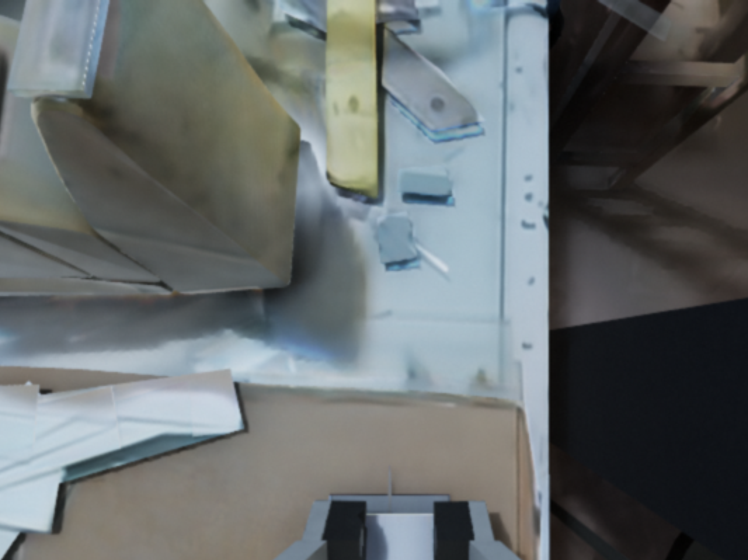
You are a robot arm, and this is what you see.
Operator: How distant is the yellow strip near (357, 69) from the gripper fingertips? In cm, please.
Robot: Roughly 15.6 centimetres
Operator: How distant is the grey pointed strip near (435, 96) from the gripper fingertips? In cm, please.
Robot: Roughly 14.6 centimetres
